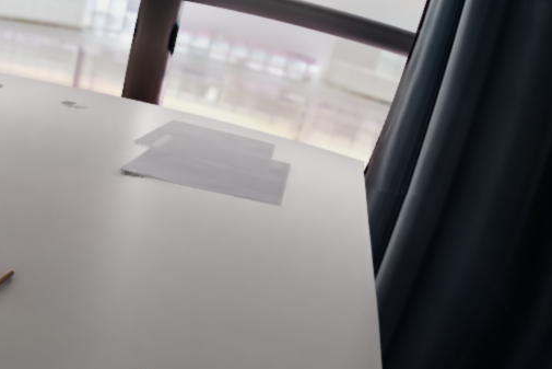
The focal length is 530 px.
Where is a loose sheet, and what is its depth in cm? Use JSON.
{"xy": [143, 163], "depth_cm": 62.7}
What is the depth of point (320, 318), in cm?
39.9
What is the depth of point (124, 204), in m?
0.501
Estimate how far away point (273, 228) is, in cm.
54.2
